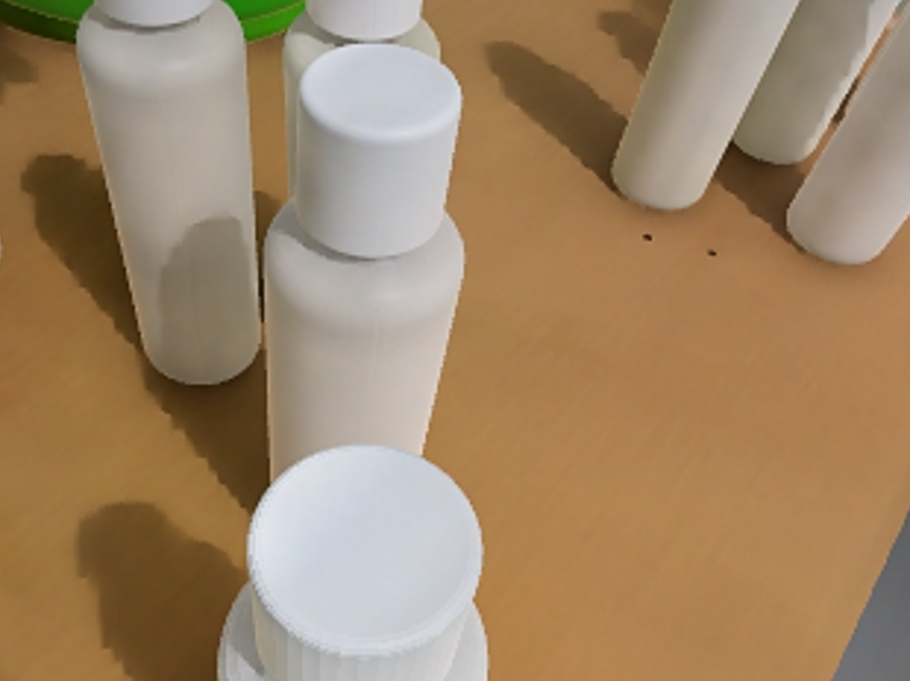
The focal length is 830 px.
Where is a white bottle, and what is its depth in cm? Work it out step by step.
Pixel: (201, 239)
Edge pixels: (97, 146), (249, 138)
Apparent size = sqrt((249 - 97)**2 + (146 - 138)**2) = 152 px
Actual size ~ 3.6 cm
Distance from the camera = focal length * actual size / apparent size = 830 * 3.6 / 152 = 19.7 cm
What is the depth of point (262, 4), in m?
0.34
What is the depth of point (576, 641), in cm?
22.1
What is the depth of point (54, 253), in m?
0.29
